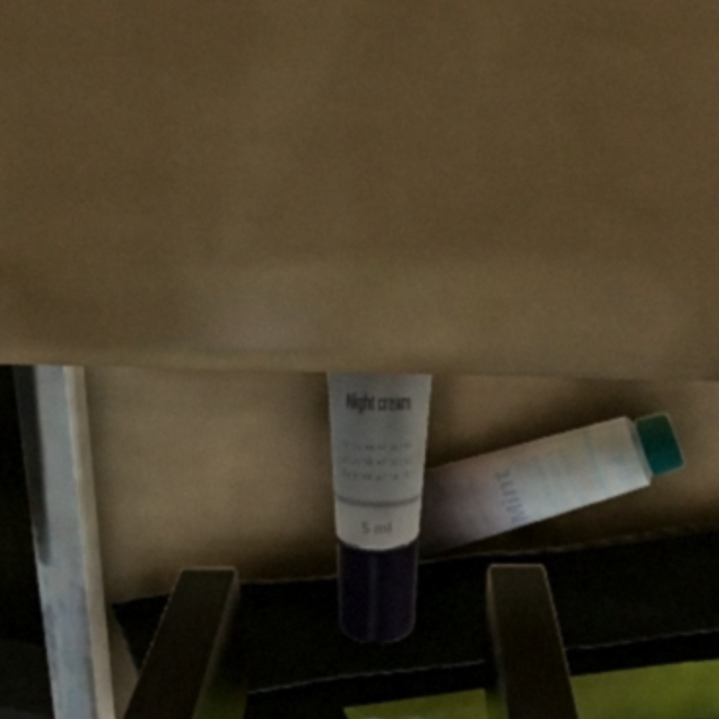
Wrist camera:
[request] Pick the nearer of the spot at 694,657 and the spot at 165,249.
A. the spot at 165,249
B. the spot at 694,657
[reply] A
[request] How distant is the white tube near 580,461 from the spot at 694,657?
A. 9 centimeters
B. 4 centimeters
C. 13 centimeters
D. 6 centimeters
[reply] D
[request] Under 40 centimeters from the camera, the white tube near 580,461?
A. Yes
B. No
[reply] A
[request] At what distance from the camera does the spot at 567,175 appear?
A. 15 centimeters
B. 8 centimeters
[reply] B
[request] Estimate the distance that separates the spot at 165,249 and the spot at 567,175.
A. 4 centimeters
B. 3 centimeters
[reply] A
